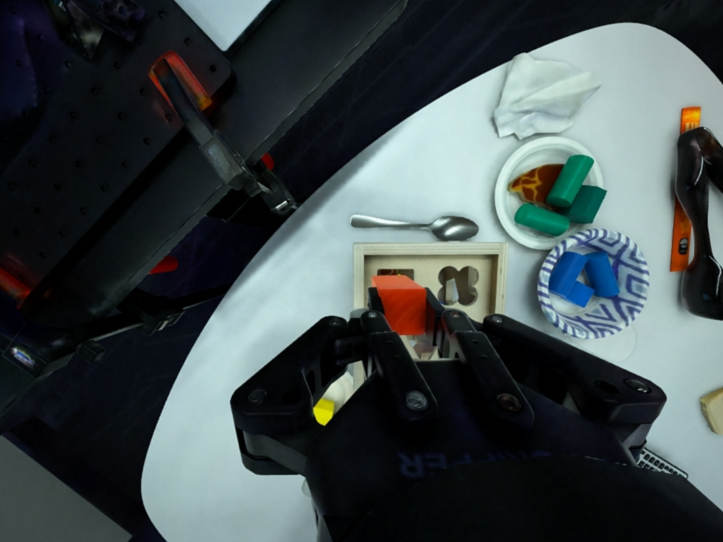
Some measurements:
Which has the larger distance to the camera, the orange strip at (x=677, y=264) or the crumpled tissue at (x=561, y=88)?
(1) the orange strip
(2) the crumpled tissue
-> 1
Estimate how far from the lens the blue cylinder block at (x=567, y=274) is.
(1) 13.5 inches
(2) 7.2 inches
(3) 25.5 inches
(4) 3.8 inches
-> 1
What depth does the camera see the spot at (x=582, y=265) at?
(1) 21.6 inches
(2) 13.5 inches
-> 2
